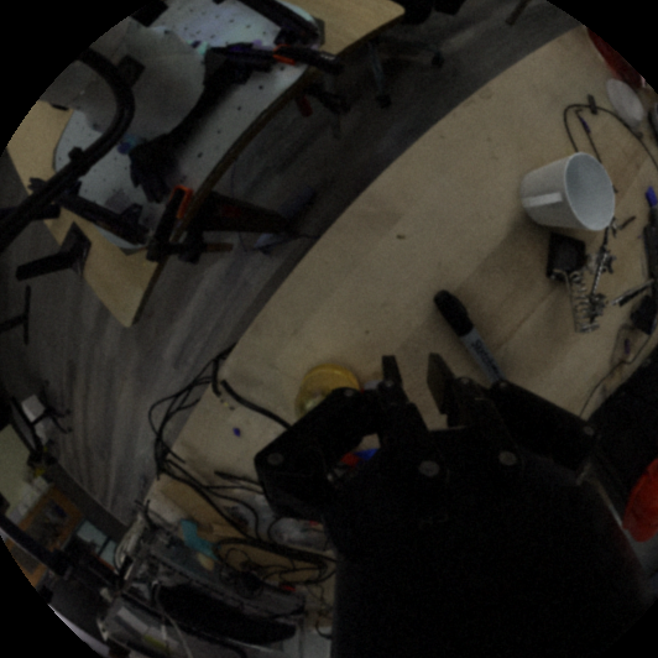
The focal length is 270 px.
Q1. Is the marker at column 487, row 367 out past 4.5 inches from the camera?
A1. Yep

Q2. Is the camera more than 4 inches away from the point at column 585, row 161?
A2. Yep

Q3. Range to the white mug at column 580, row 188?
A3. About 7 inches

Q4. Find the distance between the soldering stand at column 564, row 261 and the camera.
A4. About 9 inches

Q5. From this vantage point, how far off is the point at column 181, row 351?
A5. About 53 inches

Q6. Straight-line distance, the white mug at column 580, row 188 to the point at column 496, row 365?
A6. About 9 inches

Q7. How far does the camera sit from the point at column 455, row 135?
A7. About 8 inches

